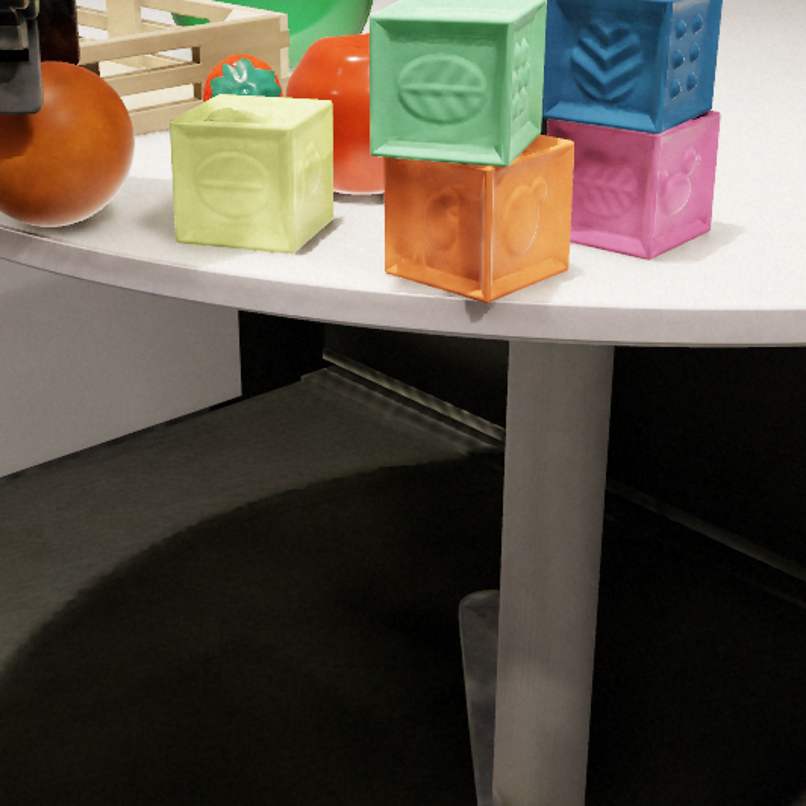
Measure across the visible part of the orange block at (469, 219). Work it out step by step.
Actual span ≈ 7.4 cm
Edges: (384, 221), (570, 217)
Apparent span = √((570 - 384)² + (221 - 217)²) = 186 px
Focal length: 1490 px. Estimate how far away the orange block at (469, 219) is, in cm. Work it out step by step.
Depth = focal length · actual span / apparent span = 1490 · 7.4 / 186 = 59.3 cm
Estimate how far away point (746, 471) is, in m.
1.824
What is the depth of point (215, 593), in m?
1.793
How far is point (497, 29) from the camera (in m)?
0.531
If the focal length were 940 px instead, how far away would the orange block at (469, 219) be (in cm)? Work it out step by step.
Depth = focal length · actual span / apparent span = 940 · 7.4 / 186 = 37.4 cm
